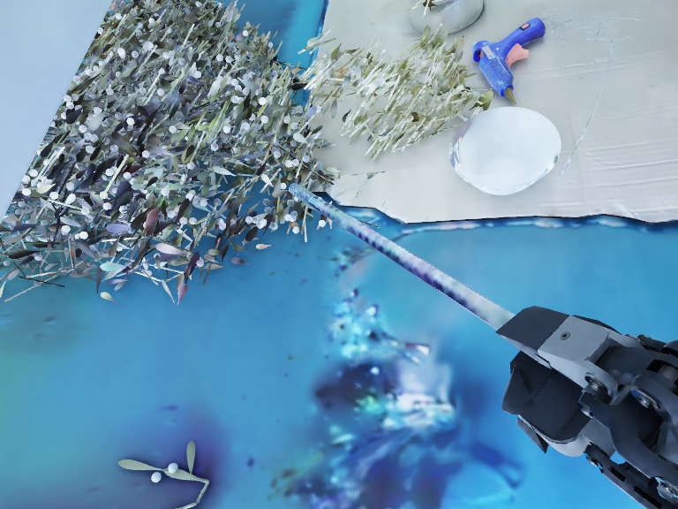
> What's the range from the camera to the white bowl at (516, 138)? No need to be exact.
It's about 0.56 m away.
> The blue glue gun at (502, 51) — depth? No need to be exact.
0.63 m, roughly.
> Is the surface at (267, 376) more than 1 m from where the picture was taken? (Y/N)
N.
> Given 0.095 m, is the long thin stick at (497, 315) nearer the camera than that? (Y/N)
N.
